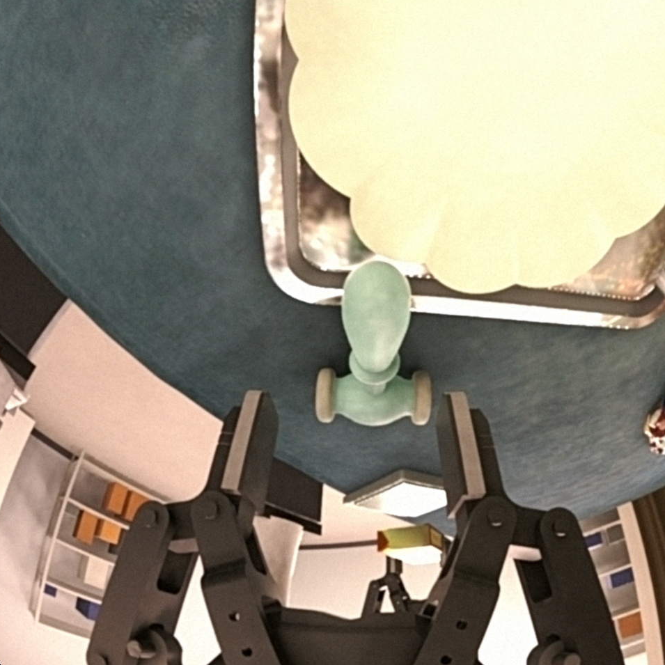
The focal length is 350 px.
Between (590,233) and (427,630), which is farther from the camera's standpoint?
(590,233)

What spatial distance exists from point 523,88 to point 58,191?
23.5 centimetres

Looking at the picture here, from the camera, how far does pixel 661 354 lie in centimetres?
19.6

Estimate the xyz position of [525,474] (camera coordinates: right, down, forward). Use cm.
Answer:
(23.3, 17.9, 36.0)

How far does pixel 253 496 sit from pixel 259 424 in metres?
0.023

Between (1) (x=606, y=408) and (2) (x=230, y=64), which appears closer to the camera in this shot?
(2) (x=230, y=64)

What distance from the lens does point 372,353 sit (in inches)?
5.99

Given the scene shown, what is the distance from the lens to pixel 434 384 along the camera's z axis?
9.21 inches

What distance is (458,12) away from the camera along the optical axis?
7.8cm

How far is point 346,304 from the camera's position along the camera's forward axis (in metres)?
0.138

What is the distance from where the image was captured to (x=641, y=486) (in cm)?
47.5

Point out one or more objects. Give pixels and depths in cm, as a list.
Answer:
- light green mallet (384, 283): 12.9 cm
- digital scale (388, 489): 34.5 cm
- scalloped plate (547, 104): 9.5 cm

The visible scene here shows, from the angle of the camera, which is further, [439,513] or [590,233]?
[439,513]

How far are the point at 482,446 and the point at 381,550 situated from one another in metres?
0.269

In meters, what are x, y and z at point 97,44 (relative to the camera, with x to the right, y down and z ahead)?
(-0.110, -0.124, 0.093)

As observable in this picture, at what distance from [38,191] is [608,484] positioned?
2.577ft

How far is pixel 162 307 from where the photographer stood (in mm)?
203

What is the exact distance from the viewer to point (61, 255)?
178 mm
